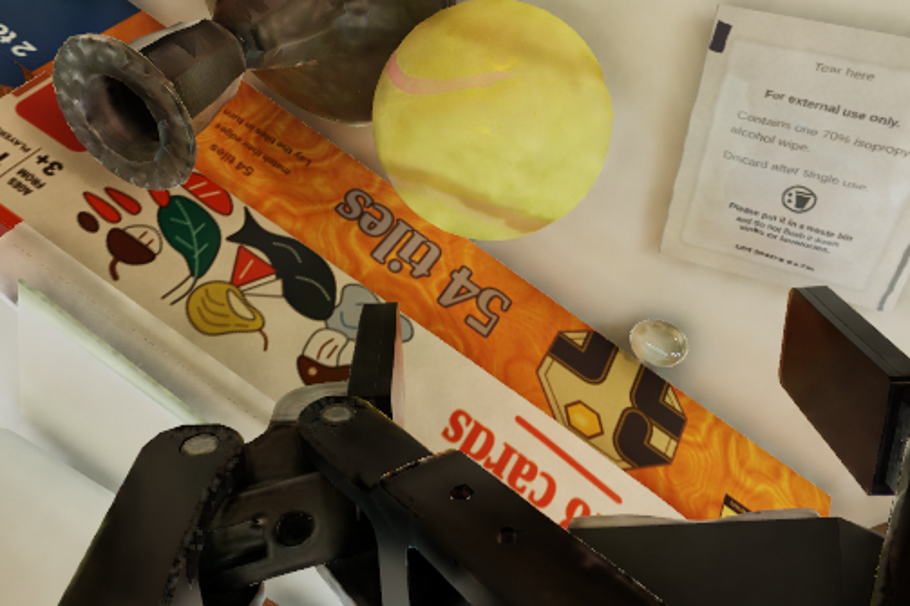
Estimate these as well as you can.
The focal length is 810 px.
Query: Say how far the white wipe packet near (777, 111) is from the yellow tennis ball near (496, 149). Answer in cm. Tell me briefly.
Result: 7.9 centimetres or so.
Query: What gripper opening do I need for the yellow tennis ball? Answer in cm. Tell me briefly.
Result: Roughly 6.0 centimetres.
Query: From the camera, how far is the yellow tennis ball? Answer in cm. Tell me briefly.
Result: Roughly 19.0 centimetres.
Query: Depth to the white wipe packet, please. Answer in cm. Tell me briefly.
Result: About 21.1 centimetres.
